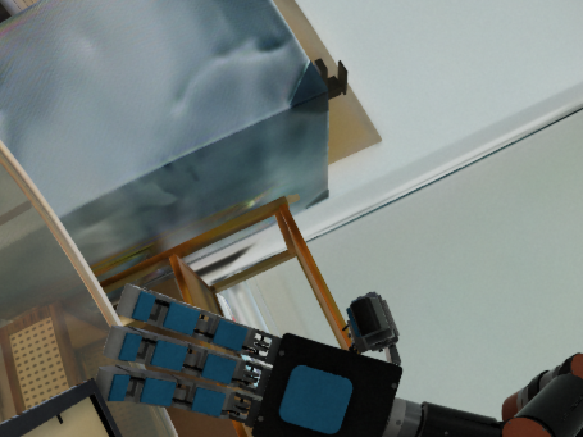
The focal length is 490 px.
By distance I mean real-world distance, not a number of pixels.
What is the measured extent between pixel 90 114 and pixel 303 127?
14.20 inches

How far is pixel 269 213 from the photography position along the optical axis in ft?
3.065

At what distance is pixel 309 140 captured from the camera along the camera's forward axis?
87.8cm

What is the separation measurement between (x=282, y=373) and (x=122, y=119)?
52.4 centimetres

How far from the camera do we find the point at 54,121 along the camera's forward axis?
0.768 meters

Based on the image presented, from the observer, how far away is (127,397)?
0.371 m

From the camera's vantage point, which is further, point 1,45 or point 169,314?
point 1,45

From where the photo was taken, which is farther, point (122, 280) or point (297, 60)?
point (122, 280)

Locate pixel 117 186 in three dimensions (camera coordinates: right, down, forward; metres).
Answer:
(-0.268, -0.049, 0.727)

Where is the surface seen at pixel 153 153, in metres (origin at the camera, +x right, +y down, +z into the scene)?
(-0.214, -0.101, 0.738)

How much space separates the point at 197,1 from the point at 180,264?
1.589ft

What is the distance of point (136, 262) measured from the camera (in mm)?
1047

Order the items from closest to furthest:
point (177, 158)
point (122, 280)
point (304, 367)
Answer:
1. point (304, 367)
2. point (177, 158)
3. point (122, 280)

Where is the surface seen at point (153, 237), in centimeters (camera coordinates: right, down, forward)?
(-27.8, 3.9, 96.6)

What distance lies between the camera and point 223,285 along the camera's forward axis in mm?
1139

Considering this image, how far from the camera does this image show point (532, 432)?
1.391 ft

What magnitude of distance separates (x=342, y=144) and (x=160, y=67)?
61.5 cm

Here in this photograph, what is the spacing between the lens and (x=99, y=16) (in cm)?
82.4

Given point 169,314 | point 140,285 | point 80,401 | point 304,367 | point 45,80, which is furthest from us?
point 140,285

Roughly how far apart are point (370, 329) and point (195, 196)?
2.036 feet

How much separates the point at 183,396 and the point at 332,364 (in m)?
0.135

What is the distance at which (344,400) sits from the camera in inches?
16.19

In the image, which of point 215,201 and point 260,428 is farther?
point 215,201
